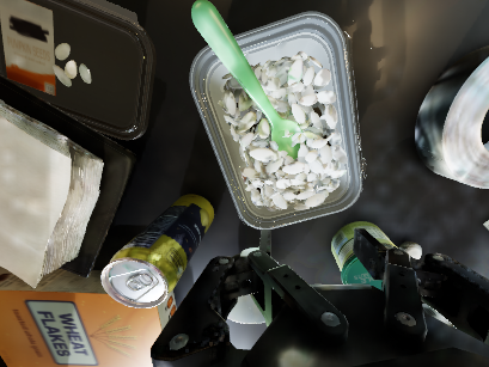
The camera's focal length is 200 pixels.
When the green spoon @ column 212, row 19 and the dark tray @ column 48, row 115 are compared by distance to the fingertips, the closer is the green spoon.
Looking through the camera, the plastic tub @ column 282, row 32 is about 6.7 inches away.
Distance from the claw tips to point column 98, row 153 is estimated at 9.9 inches.
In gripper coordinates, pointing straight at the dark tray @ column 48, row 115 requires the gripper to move up.
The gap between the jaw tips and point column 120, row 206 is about 11.4 inches.
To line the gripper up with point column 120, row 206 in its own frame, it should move 10.2 inches left and 0.5 inches down.
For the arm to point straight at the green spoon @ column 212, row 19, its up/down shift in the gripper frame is 6.5 inches up.
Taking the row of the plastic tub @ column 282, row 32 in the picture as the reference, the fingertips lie below it.
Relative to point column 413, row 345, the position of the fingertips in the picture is higher.
